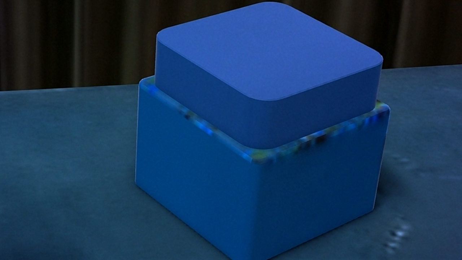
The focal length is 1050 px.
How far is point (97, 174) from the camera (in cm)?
39.1
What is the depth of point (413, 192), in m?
0.397
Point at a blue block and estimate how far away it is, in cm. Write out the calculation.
Location: (219, 148)
Endpoints: (137, 126), (386, 135)
Span in pixels = sqrt((386 - 137)^2 + (135 - 126)^2) = 249 px
Actual span ≈ 8.7 cm
Distance from the camera = focal length * actual span / span in pixels = 1050 * 8.7 / 249 = 36.7 cm
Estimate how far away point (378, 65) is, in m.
0.351
